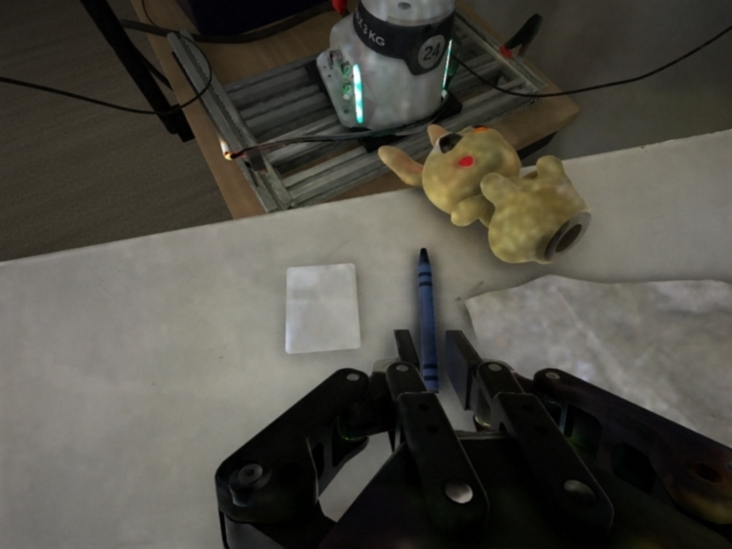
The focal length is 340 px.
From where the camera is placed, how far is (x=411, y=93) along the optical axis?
0.439m

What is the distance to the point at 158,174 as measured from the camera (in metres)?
1.557

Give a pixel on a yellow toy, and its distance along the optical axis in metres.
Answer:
(470, 156), 0.183 metres

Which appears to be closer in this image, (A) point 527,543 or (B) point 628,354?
(A) point 527,543

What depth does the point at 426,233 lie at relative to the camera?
21.4 centimetres

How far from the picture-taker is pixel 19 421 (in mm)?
167

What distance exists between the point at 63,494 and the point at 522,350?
0.234 meters

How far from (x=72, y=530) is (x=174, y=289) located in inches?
4.60

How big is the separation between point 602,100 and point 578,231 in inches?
47.73

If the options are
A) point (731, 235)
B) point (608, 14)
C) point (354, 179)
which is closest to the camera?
point (731, 235)

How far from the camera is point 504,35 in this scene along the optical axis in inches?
57.36

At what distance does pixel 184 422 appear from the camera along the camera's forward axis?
0.168m

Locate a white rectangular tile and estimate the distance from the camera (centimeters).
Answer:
(323,294), 19.4 centimeters

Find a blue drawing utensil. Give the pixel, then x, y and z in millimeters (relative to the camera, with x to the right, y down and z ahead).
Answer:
(432, 382), at (33, 54, 169)

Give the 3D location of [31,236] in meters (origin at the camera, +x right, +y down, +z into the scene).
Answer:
(-1.409, -0.158, 1.415)

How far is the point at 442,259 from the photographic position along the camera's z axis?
0.677 feet

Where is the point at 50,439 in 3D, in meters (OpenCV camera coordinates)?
(-0.154, 0.080, 0.164)

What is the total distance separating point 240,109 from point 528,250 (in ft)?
1.763

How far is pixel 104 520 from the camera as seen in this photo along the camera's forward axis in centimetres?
15.1

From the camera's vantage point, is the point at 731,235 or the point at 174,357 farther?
the point at 731,235
